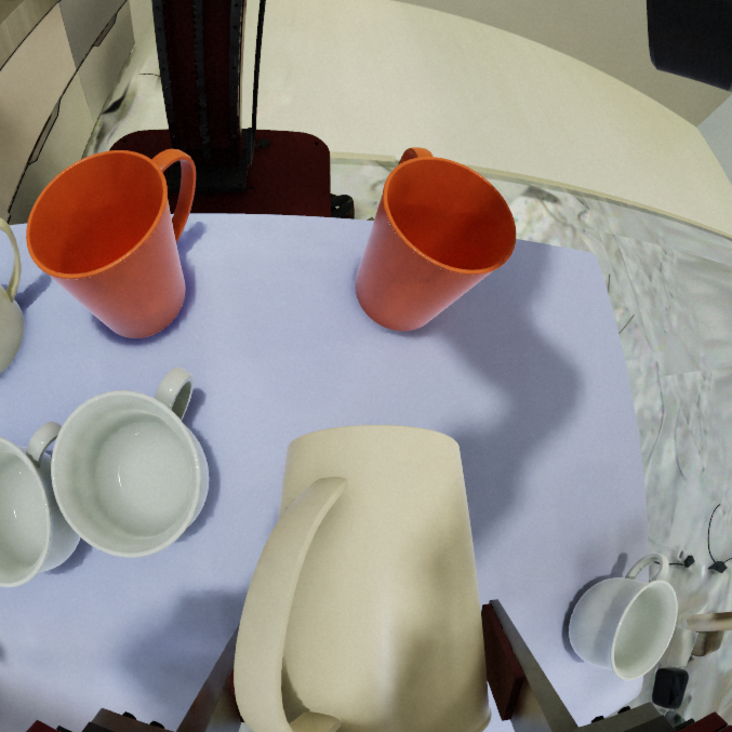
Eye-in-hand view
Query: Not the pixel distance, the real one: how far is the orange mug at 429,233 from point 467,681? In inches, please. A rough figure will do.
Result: approximately 11 inches
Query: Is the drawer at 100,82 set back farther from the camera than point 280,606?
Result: yep
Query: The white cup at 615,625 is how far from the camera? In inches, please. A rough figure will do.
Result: approximately 8 inches
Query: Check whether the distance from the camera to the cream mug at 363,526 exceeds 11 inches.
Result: nope
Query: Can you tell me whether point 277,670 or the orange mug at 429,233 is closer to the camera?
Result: point 277,670
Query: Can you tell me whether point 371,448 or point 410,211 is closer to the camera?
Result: point 371,448
